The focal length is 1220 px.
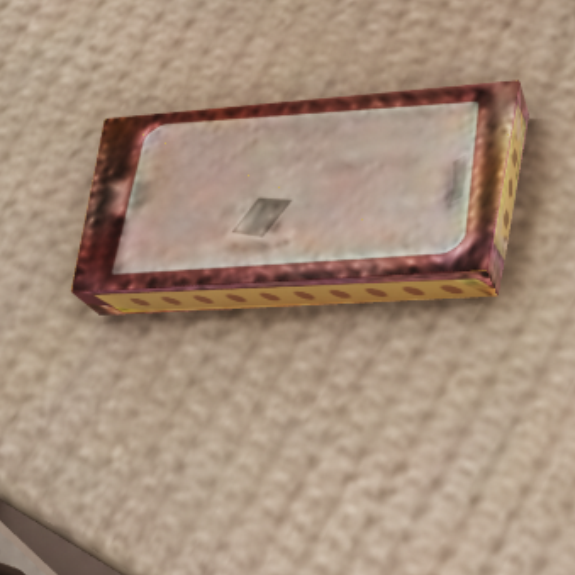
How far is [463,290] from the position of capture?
1.148ft

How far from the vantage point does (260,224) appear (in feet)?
1.199

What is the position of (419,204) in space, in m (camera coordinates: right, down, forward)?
(0.038, -0.024, 0.351)

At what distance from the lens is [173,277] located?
36.8cm

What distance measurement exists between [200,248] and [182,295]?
0.016 meters

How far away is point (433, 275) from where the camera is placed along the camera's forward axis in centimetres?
34.2

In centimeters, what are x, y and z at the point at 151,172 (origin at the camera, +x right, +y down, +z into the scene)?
(-4.2, -3.5, 38.6)

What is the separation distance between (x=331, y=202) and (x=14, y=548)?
2.612ft

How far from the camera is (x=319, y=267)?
353 millimetres

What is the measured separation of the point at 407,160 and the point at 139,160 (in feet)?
0.284

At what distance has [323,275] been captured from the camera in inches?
13.84

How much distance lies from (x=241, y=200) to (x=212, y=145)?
0.076 ft

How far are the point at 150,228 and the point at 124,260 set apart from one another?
12 mm

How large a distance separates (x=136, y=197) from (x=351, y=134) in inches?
2.74

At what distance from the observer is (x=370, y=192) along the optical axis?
0.357 metres

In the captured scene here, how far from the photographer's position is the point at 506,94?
35.6cm

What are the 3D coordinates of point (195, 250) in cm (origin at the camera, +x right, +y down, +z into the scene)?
(-2.7, -1.1, 36.9)

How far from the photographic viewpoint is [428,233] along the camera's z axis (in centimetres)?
34.6
